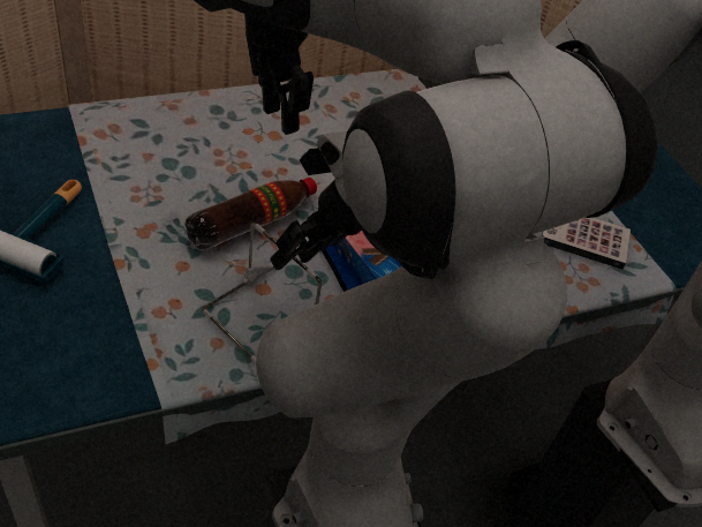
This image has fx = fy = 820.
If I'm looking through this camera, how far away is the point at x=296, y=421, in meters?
Around 1.98 meters
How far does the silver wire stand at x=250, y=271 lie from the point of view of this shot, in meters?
Around 1.29 meters
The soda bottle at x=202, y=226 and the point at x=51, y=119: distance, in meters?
Around 0.45 meters
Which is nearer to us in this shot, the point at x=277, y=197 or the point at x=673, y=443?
The point at x=673, y=443
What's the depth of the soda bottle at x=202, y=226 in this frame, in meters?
Around 1.30 meters
